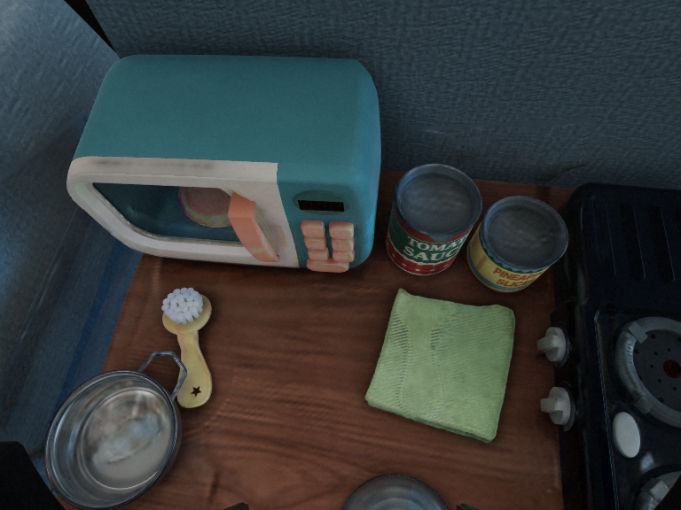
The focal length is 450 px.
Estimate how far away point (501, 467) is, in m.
0.349
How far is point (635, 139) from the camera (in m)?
0.389
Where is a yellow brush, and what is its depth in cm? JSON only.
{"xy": [188, 307], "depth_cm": 37.9}
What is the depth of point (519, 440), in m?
0.357
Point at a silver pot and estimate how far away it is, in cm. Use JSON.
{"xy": [128, 444], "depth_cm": 36.0}
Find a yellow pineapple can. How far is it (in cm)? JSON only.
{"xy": [516, 220], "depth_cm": 38.1}
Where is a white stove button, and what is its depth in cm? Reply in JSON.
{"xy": [624, 425], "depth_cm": 31.9}
